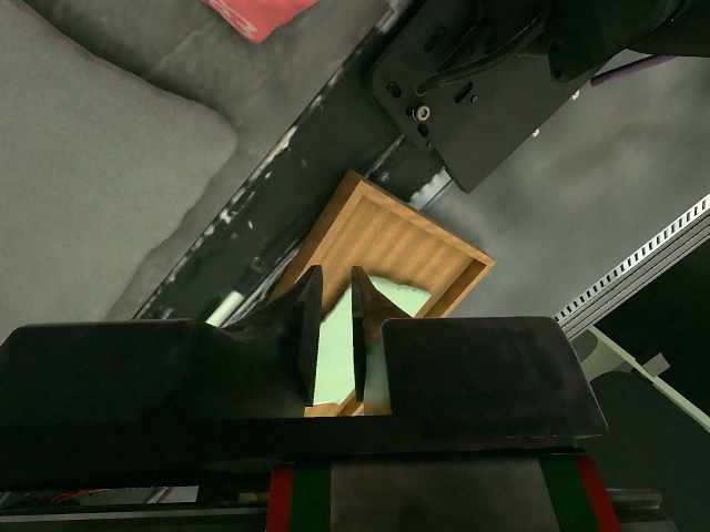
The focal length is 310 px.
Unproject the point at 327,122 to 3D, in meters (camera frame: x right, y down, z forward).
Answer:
(-0.018, -0.097, 0.211)

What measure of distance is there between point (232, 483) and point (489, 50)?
9.89 inches

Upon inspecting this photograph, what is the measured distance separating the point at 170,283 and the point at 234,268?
4.8 centimetres

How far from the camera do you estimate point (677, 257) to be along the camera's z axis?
0.513 m

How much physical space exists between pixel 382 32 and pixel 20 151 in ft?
0.672

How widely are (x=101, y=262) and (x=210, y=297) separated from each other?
3.07 inches

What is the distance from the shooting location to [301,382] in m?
0.100

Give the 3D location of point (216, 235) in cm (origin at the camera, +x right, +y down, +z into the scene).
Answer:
(-10.3, -2.3, 23.1)

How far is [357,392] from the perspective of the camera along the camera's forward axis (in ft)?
0.350

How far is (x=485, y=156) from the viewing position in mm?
252

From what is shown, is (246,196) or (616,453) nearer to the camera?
(246,196)

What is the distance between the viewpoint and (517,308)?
16.98 inches

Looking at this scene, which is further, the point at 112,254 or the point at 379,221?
the point at 379,221

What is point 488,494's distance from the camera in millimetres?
27

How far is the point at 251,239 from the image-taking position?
24.2cm

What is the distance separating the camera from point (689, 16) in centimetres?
10.3

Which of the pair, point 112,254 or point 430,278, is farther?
point 430,278
